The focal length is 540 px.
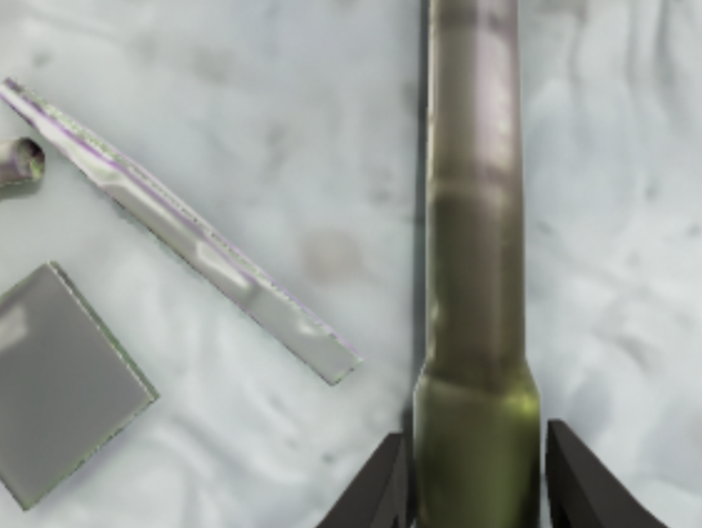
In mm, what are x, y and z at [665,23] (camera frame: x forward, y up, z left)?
(106, 55, -72)

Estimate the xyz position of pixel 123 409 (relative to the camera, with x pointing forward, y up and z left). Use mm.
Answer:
(134, -31, 47)

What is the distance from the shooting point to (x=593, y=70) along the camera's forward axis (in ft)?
0.36

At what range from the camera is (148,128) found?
0.443ft

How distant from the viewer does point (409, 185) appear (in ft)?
0.40

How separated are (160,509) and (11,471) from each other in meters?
0.03

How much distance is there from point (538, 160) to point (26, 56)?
12.5 centimetres

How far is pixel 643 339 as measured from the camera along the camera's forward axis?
10.9 cm

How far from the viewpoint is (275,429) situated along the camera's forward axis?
12.9cm

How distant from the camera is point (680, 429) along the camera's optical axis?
10.7 centimetres

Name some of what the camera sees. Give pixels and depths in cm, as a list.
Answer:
- grey sandpaper square (56, 409): 13.7 cm
- thin metal strip (294, 322): 12.4 cm
- stepped metal rod (474, 202): 9.9 cm

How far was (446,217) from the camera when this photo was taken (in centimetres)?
10.2

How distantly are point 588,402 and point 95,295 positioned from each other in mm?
115

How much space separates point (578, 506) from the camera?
76mm
